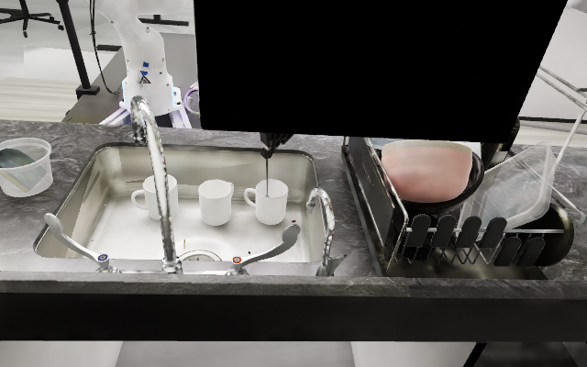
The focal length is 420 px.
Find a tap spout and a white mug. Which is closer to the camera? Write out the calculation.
Tap spout: pixel (138, 111), depth ≈ 54.0 cm
White mug: pixel (216, 211), depth ≈ 98.4 cm
Comparison: 54.0 < 98.4
Closer: tap spout
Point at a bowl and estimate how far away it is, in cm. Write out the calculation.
Pixel: (411, 178)
Edges: (388, 174), (469, 174)
Apparent span = 469 - 388 = 81 px
Actual span ≈ 12.9 cm
Distance = focal length · actual span / apparent span = 420 · 12.9 / 81 = 66.9 cm
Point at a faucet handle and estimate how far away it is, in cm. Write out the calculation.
Pixel: (57, 225)
Edges: (44, 218), (108, 266)
Apparent span = √((108 - 44)² + (266 - 218)²) = 80 px
Actual span ≈ 12.3 cm
Distance = focal length · actual span / apparent span = 420 · 12.3 / 80 = 64.6 cm
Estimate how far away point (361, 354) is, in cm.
132.7
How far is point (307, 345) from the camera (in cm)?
145.4
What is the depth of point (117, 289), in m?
0.54
